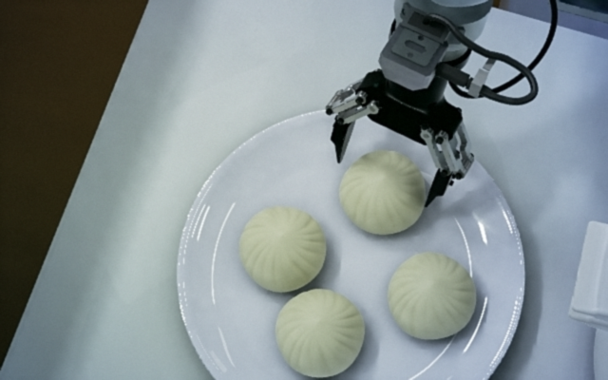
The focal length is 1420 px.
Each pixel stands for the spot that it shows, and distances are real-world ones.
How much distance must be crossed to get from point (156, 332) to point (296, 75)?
28.4cm

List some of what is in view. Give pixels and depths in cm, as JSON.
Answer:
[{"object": "steamed baozi", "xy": [369, 187], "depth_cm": 127.7}]

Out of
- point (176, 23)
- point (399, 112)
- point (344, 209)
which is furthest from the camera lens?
point (176, 23)

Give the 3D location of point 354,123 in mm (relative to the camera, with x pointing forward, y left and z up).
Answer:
(1284, -46, 60)

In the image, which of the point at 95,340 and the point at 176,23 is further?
the point at 176,23

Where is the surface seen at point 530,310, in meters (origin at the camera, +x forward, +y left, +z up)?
(1.292, -0.206, -0.109)

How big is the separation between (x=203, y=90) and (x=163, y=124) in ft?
0.17

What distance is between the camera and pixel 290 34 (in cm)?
138.8

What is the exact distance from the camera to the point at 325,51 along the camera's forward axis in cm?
138.1

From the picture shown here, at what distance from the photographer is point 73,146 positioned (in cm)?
215.3

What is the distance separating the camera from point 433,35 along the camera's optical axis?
108.6 cm

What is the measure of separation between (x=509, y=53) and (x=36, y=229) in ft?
3.17

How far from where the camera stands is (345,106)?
1.23m

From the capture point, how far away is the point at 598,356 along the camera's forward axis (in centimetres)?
124.6

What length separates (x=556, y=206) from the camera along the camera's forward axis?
4.345 ft

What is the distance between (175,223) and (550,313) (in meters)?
0.35

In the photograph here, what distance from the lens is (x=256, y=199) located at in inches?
52.13

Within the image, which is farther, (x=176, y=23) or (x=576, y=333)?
(x=176, y=23)
